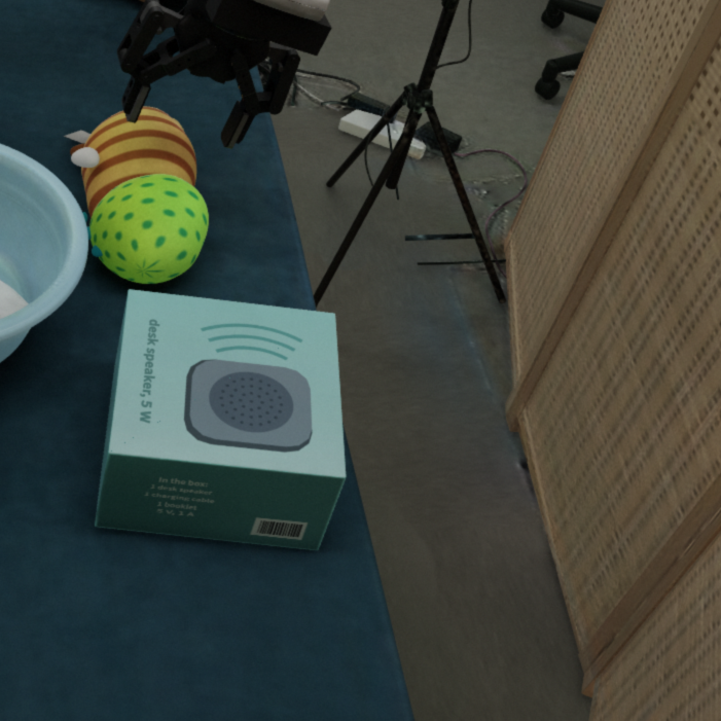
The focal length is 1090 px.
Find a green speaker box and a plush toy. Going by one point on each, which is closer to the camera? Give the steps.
Green speaker box: at (216, 419), depth: about 76.2 cm
Plush toy: at (152, 153), depth: about 97.9 cm
Compare the depths: 76.2 < 97.9
Answer: green speaker box
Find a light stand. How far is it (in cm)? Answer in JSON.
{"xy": [413, 96], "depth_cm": 186.8}
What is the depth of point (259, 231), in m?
1.056
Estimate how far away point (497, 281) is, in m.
2.150
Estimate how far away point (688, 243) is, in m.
1.438
